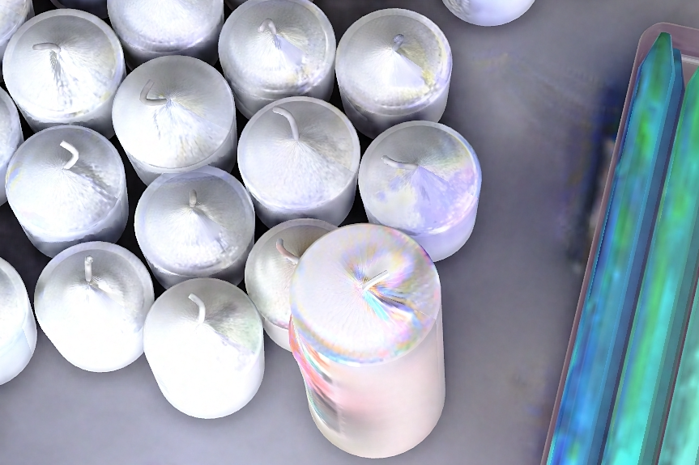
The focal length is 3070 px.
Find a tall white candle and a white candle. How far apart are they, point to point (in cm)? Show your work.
Tall white candle: at (339, 331), depth ≈ 88.4 cm
White candle: at (164, 103), depth ≈ 96.7 cm
Offset across the image ≈ 9.1 cm
Depth offset = 96.7 - 88.4 = 8.3 cm
Distance = √(offset across the image² + depth offset²) = √(9.1² + 8.3²) = 12.3 cm
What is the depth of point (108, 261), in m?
0.96
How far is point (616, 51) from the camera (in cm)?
102.6
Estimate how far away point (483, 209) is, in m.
1.01
